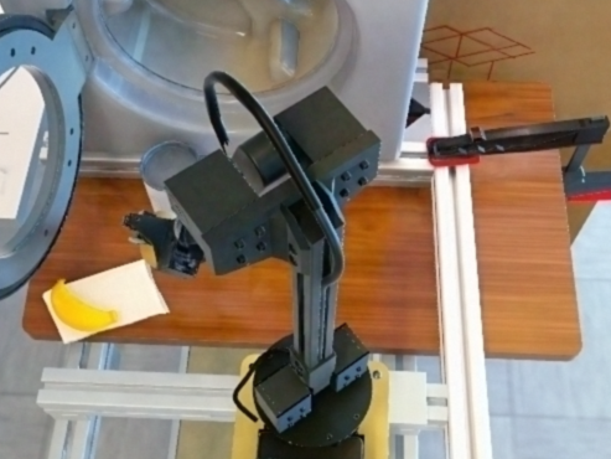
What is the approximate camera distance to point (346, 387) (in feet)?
2.127

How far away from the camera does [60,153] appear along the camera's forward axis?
2.522 feet

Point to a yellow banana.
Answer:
[86,313]

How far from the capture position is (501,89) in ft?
3.263

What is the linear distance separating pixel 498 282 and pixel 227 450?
0.705 meters

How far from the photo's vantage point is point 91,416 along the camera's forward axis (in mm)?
814

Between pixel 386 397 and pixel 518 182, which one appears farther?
pixel 518 182

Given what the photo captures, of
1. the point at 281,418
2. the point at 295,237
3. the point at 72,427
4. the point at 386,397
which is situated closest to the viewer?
the point at 295,237

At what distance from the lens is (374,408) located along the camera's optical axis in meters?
0.737

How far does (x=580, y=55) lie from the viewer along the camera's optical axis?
3.314ft

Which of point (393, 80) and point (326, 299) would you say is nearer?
point (326, 299)

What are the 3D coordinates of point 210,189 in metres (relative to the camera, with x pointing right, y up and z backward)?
(-0.047, 0.020, -0.390)

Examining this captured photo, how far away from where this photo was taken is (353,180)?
1.350ft

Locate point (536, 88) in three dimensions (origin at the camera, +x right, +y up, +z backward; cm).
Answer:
(29.1, 17.7, -99.5)

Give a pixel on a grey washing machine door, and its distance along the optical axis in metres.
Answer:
[27,93], 0.693 metres

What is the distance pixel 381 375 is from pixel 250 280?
19.6 cm

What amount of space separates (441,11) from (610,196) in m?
0.324

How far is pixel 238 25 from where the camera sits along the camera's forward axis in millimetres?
899

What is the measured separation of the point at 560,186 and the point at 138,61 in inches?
19.70
